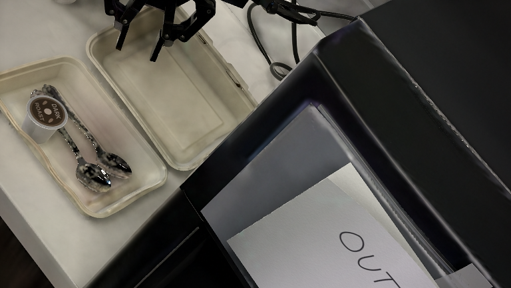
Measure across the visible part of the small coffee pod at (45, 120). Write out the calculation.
Physical size ≈ 4.6 cm
Edge pixels: (27, 102), (55, 130)
Apparent size = √((55 − 27)² + (130 − 102)²) = 40 px
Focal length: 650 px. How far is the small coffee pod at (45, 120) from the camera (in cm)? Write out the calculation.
Distance = focal length × physical size ÷ apparent size = 650 × 4.6 ÷ 40 = 74.7 cm
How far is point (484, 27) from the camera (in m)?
0.631
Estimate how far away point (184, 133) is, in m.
0.942
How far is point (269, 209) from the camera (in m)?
0.505
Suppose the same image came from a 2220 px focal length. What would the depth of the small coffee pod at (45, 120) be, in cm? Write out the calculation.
Distance = focal length × physical size ÷ apparent size = 2220 × 4.6 ÷ 40 = 255.3 cm
